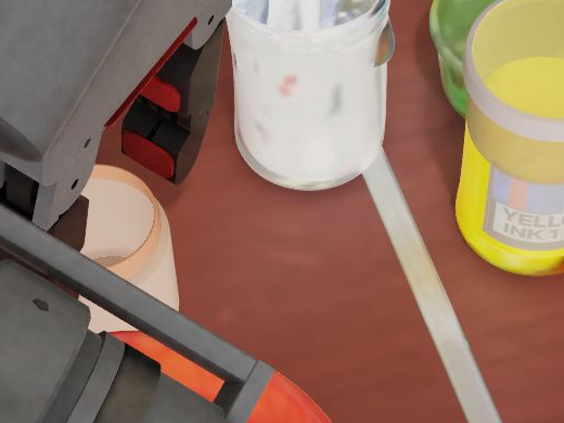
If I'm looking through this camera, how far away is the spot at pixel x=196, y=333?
55.2 centimetres.

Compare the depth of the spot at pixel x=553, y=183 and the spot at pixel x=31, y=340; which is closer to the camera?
The spot at pixel x=31, y=340.

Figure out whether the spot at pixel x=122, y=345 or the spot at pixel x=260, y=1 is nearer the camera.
The spot at pixel x=122, y=345.

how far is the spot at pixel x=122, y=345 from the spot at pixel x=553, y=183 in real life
48.4 centimetres.

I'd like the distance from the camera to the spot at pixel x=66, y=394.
52.2 centimetres.

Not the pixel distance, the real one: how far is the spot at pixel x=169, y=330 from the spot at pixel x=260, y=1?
54.6 centimetres.

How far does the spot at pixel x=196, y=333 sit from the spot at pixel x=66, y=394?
5.1 centimetres.

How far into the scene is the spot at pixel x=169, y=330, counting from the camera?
55.0 centimetres.

